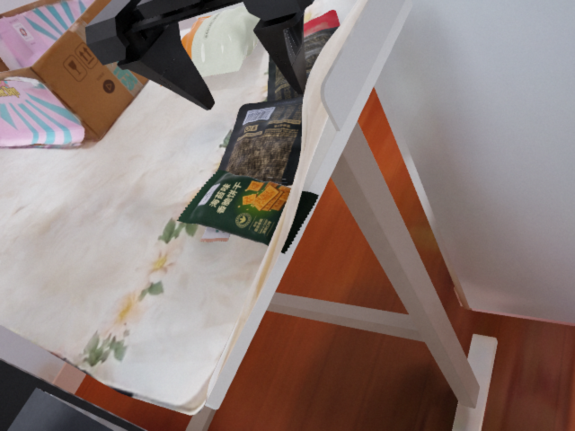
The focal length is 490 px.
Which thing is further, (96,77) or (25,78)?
(96,77)

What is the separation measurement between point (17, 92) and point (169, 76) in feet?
0.877

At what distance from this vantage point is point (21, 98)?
54.9 cm

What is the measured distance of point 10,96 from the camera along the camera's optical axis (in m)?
0.555

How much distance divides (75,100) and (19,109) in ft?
0.304

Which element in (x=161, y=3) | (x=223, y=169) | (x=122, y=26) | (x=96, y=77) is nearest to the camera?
(x=161, y=3)

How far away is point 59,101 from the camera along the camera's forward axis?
20.55 inches

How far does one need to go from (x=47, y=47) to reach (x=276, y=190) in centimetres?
61.0

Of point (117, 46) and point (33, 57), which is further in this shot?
point (33, 57)

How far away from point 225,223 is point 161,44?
0.494ft

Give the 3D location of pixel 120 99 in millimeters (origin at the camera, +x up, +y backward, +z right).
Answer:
(138, -578, -198)

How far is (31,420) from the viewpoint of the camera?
1.096ft

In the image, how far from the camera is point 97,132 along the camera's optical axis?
55.8cm

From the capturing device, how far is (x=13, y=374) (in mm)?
654

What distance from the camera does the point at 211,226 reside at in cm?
34.9

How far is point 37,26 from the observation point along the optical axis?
0.728 meters

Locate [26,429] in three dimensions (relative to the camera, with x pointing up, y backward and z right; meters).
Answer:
(-0.146, -0.331, -0.177)
